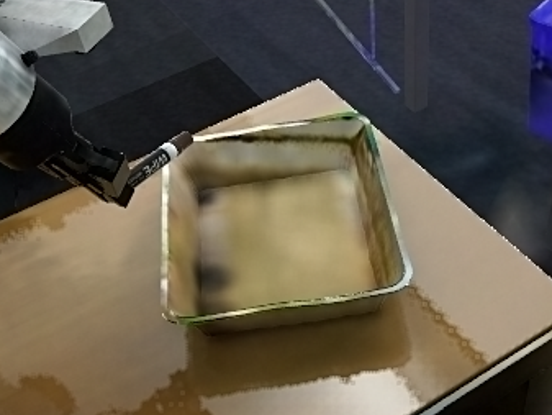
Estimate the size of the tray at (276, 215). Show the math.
Real size ≈ 25.7 cm
Edges: (162, 244), (394, 206)
Size in the image = √((394 - 162)² + (244 - 206)²) = 235 px
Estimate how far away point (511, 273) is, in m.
0.873
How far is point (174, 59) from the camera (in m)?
2.678
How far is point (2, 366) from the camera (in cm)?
84.4
